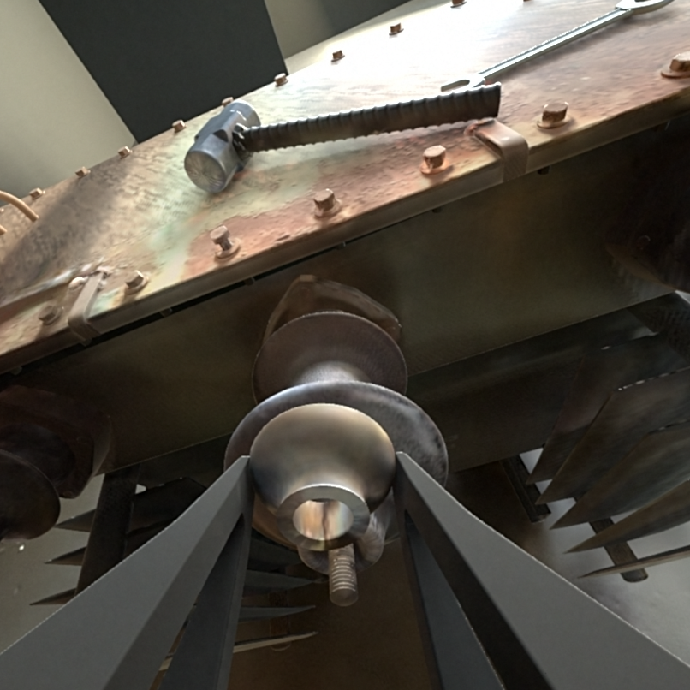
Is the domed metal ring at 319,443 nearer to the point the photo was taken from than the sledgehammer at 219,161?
Yes.
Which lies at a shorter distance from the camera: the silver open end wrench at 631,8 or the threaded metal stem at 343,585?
That would be the threaded metal stem.
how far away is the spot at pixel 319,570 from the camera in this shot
That's 18 centimeters.
